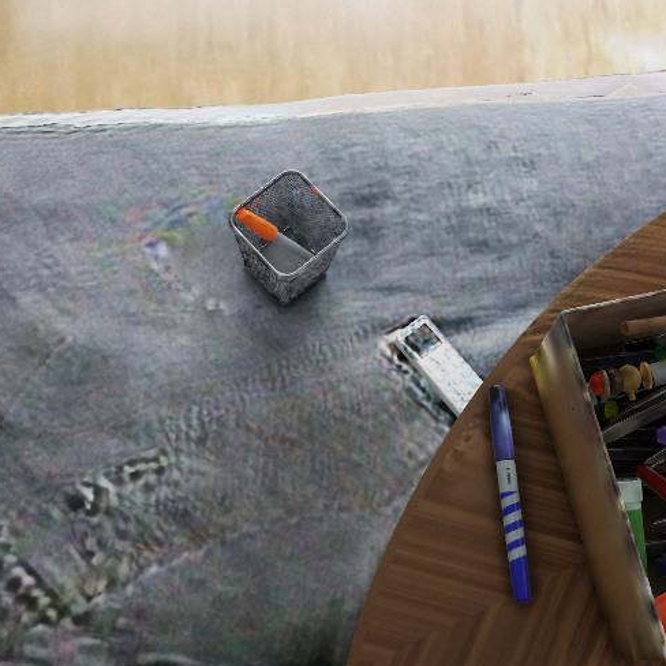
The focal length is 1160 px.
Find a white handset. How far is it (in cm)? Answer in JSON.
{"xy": [452, 391], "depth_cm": 123.7}
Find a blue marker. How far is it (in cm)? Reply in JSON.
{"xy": [515, 516], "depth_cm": 72.4}
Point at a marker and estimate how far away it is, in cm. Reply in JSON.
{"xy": [264, 232], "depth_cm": 121.5}
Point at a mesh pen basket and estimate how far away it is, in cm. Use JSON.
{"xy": [276, 264], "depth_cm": 129.6}
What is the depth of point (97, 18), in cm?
187.7
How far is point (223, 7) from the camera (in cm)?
188.1
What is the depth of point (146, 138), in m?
1.378
